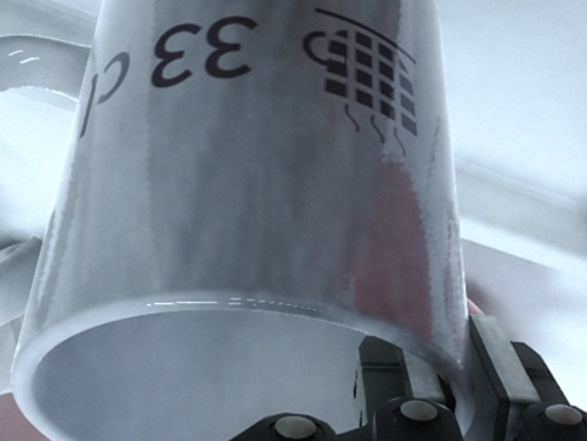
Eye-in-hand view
Say which is nearer to the lens: point 188,4 or point 522,405. point 522,405
How far away does the white mug at pixel 299,67 sit from the point where this was shot, in mm? Digits only. 145
How far is the white mug at pixel 299,67 away from point 420,250, in mm? Digits only. 38
Point 156,355 vs point 420,250: how much deeper into the scene is the first, in mm? Digits only. 53
Camera distance of point 197,63, in mm? Digits only. 147
In the actual world, point 197,63 is how far from point 188,4, in mm? Digits only. 17
Roughly how far is point 522,405 from point 159,305 in the actual scene, in mm? Digits only. 58
Please identify which of point 159,305 and point 318,410 is nearest the camera. point 159,305
